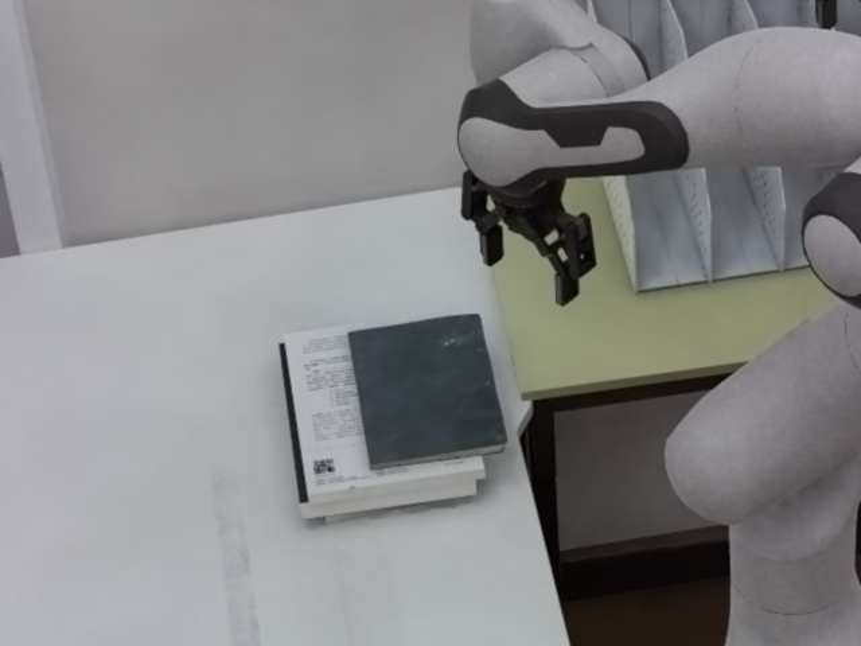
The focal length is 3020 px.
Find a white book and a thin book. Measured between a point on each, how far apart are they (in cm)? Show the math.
White book: at (341, 436), depth ≈ 314.3 cm
Thin book: at (432, 360), depth ≈ 320.9 cm
Gap across the image ≈ 12.4 cm
Depth gap = 320.9 - 314.3 = 6.6 cm
Straight-line distance = sqrt(gap across the image^2 + depth gap^2) = sqrt(12.4^2 + 6.6^2) = 14.0 cm
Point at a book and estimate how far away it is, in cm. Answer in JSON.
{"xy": [402, 495], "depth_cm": 310.3}
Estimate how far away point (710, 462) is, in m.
2.49
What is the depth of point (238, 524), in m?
3.13
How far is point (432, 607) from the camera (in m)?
3.02
